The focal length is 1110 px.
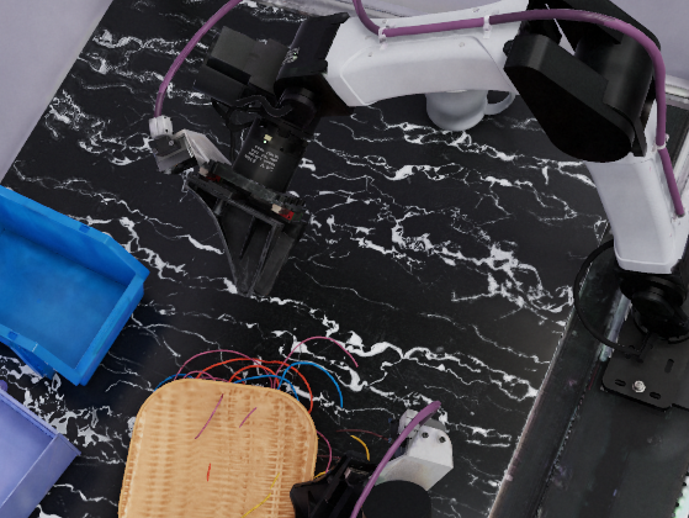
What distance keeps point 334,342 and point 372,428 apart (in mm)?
107

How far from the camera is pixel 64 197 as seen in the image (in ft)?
4.419

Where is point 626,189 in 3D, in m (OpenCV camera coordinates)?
(0.234, -0.058, 0.954)

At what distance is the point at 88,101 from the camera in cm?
140.9

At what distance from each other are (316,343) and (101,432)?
0.257m

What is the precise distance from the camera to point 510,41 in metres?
0.835

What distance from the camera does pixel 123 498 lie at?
114.4 cm

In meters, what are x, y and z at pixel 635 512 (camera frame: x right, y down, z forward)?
(0.281, 0.246, 1.102)

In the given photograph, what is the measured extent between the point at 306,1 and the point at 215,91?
488 mm

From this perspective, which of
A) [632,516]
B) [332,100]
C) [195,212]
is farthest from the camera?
[195,212]

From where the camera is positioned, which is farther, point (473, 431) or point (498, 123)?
point (498, 123)

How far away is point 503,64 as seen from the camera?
0.846m

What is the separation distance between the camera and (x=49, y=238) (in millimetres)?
1270

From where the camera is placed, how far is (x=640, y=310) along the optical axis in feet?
3.568

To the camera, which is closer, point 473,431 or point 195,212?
point 473,431

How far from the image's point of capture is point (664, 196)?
38.25 inches

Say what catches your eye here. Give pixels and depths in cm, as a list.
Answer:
- light tan basket (186, 517): 114.2 cm
- blue open box (58, 317): 126.8 cm

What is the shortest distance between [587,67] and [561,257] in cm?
43.0
